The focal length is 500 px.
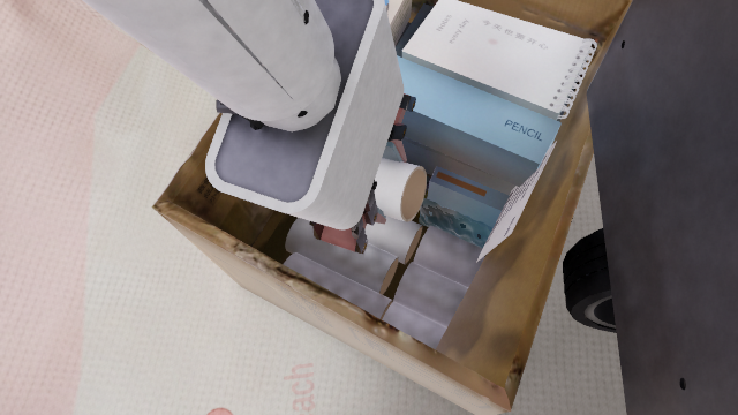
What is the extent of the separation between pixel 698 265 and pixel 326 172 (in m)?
0.139

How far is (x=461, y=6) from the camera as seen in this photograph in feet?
1.408

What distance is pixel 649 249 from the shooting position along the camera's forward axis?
0.219 m

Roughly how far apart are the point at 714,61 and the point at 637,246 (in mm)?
89

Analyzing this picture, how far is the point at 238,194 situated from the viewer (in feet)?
0.559

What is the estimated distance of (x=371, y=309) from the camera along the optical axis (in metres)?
0.425

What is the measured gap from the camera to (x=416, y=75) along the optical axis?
0.408 m

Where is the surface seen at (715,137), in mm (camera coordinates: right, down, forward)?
(122, -25, 175)

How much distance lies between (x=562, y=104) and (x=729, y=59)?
207 millimetres

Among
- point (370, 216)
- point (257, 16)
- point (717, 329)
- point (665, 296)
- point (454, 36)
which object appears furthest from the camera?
point (454, 36)

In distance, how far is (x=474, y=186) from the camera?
437mm

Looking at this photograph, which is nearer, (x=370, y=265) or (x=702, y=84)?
(x=702, y=84)

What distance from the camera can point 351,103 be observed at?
16.8 centimetres

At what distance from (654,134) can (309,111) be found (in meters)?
0.159

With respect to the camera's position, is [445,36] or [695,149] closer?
[695,149]

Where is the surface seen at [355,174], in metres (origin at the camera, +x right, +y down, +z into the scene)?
(-0.005, -0.014, 0.205)

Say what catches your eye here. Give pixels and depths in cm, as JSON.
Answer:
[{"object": "white spiral notebook", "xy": [559, 59], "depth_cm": 39.7}]

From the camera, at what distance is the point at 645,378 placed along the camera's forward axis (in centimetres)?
21.7
